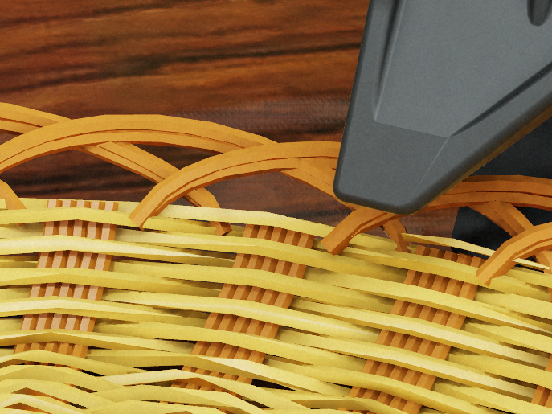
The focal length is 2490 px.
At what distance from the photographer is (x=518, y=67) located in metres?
0.331

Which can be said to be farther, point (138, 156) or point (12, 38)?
point (12, 38)

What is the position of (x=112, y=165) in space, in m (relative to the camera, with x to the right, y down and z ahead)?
(-0.030, -0.008, 0.464)

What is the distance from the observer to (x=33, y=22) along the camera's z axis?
1.731 ft

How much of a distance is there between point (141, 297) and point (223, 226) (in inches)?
0.65

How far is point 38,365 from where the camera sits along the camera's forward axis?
37.0 centimetres

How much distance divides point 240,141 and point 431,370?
48mm

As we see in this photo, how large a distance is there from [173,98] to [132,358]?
0.125 meters

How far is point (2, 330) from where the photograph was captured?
14.89 inches

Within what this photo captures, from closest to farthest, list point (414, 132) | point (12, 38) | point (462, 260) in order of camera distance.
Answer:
point (414, 132) → point (462, 260) → point (12, 38)

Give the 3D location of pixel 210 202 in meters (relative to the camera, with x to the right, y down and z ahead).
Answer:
(-0.010, -0.001, 0.377)

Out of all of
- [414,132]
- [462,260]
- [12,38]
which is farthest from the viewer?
[12,38]

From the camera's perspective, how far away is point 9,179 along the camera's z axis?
0.459 metres

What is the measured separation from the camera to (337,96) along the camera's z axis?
49.1cm

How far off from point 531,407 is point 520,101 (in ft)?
0.156

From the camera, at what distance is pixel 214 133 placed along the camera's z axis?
1.247 feet

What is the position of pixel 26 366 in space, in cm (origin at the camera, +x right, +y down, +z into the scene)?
(-3.7, 2.4, 37.1)

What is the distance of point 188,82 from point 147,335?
131 millimetres

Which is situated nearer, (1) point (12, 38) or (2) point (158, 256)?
(2) point (158, 256)

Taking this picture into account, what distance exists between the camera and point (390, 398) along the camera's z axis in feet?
1.189

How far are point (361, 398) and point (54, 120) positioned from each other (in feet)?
0.217

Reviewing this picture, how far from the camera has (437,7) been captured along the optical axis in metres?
0.337

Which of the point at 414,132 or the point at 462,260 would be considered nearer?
the point at 414,132
